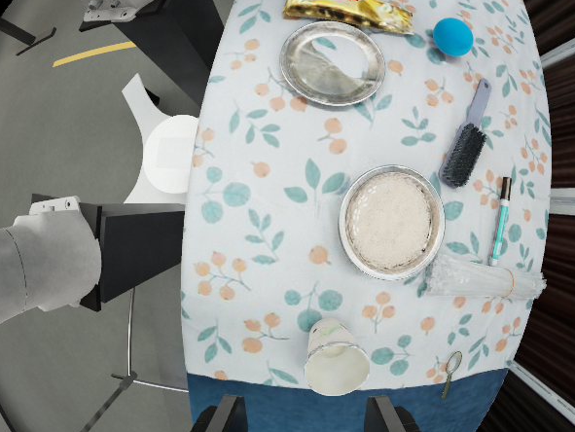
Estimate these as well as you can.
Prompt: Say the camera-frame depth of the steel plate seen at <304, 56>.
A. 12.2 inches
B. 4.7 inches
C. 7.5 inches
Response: A. 12.2 inches

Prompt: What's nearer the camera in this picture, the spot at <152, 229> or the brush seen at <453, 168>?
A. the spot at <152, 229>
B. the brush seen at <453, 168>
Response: B. the brush seen at <453, 168>

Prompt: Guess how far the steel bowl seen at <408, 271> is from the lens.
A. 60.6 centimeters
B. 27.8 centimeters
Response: B. 27.8 centimeters

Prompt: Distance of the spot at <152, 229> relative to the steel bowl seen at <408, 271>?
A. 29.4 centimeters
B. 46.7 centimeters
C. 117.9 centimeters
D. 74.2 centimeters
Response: B. 46.7 centimeters

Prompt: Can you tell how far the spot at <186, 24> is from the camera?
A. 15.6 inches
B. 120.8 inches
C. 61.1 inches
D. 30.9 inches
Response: A. 15.6 inches

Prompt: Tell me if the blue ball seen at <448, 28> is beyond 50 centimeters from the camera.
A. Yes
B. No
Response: B. No

